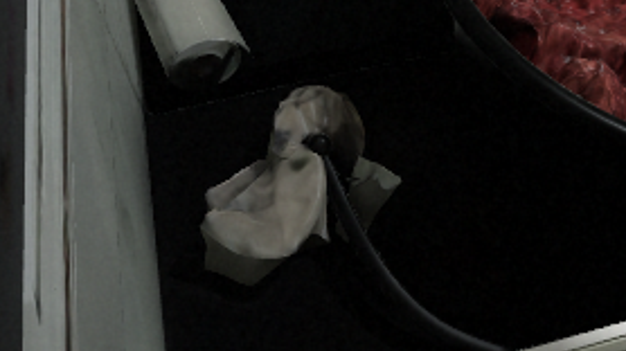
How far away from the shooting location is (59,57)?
1.840 ft

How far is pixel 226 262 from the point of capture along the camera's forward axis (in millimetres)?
820

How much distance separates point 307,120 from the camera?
83.0 cm

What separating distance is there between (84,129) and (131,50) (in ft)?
1.04

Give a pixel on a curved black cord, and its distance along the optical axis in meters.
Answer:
(464, 338), 0.754 meters

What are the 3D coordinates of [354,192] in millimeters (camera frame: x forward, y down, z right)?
(812, 17, 45)

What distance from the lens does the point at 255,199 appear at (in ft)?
2.71

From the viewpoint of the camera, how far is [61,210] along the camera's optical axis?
50.1 centimetres

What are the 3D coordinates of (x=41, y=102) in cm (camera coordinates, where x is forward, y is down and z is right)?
(50.6, -4.7, -16.8)

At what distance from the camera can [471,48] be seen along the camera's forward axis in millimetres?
798

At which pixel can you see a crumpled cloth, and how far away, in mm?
[235, 228], 786 mm

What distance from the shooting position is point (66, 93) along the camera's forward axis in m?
0.56

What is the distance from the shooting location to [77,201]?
573 mm

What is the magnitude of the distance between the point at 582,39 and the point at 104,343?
505 millimetres
